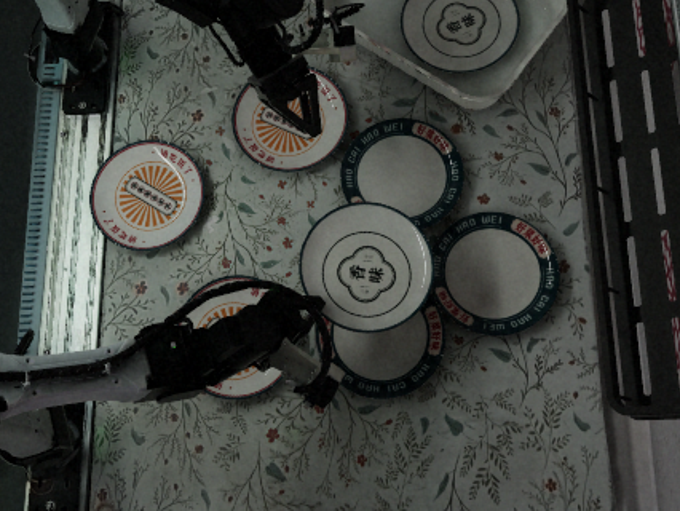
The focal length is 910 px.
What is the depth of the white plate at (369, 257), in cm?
119.8
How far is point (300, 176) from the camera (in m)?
1.381
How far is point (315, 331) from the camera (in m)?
1.306
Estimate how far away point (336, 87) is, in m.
1.399
